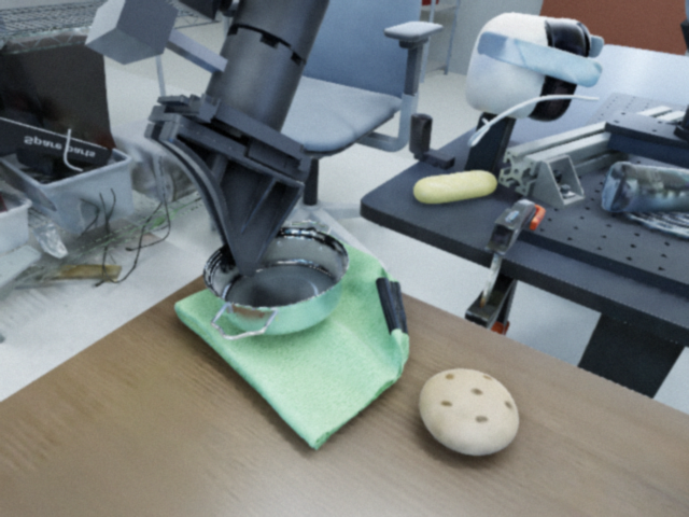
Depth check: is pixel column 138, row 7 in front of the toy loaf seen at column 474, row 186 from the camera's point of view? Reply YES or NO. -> YES.
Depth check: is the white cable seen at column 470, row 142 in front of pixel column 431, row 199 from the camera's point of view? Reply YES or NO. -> YES.
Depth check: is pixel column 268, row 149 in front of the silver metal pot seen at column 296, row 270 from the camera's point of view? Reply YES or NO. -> YES.
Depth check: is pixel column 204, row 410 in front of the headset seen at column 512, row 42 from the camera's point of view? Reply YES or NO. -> YES.
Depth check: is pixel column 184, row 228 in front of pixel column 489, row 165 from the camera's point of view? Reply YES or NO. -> NO.
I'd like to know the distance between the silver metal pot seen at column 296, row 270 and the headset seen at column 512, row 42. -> 31.5 centimeters.
